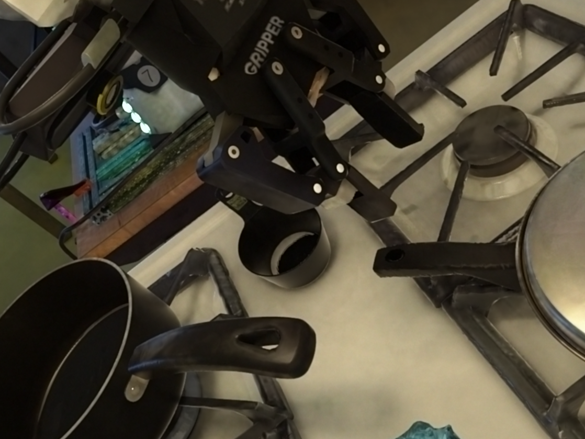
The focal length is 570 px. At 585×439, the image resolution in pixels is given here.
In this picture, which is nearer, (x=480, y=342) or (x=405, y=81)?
(x=480, y=342)

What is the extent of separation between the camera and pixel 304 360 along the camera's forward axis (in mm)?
303

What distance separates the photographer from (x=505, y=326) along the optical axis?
419 mm

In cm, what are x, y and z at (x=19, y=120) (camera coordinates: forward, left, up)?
(23.4, 11.1, 4.0)

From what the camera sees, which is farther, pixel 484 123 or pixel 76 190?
pixel 76 190

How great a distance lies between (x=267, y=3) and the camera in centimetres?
28.4

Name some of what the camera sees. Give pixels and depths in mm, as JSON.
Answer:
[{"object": "burner grate", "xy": [272, 402], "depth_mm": 446}, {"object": "black pot", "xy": [65, 345], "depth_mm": 567}]

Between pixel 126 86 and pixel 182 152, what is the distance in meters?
0.15

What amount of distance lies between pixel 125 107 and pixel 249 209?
55.7cm

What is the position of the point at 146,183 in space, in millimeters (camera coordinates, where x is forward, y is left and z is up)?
(1035, 264, 64)

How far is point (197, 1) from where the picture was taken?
0.24 metres

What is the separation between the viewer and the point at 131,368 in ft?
1.29

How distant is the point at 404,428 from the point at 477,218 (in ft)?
0.65

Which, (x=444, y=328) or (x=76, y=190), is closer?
(x=444, y=328)

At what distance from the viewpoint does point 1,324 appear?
20.52 inches

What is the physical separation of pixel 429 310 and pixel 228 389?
0.674 feet

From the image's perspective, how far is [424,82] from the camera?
1.826ft

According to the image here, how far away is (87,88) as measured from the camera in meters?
0.30
